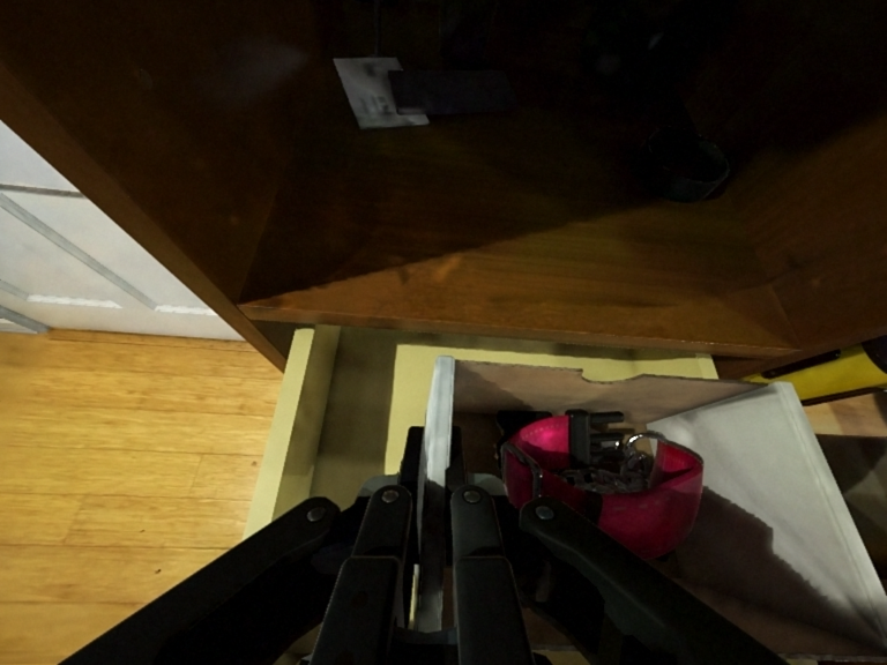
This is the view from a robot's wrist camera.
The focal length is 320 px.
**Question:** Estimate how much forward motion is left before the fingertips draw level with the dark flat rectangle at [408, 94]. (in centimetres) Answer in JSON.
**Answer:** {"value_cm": 16.5}

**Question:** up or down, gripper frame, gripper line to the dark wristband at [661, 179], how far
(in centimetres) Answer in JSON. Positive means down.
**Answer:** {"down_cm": -13.3}

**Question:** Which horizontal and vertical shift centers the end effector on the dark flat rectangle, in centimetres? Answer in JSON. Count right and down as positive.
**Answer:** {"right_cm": -2.4, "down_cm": -20.1}

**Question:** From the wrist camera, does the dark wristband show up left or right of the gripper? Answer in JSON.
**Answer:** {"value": "right"}

